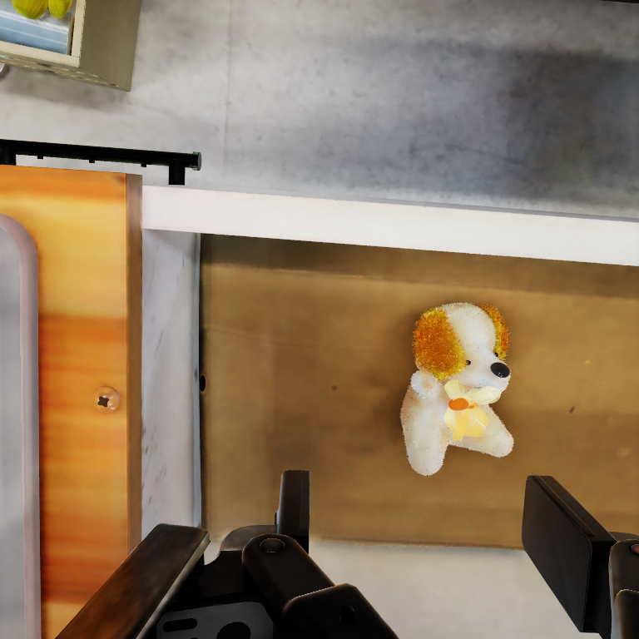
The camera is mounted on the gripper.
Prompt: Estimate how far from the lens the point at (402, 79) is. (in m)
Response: 0.673

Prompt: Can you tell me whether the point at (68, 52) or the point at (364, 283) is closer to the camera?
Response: point at (364, 283)

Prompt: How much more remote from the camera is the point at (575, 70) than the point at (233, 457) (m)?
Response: 0.411

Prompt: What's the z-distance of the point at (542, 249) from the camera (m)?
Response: 0.163

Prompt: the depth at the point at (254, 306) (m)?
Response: 0.240

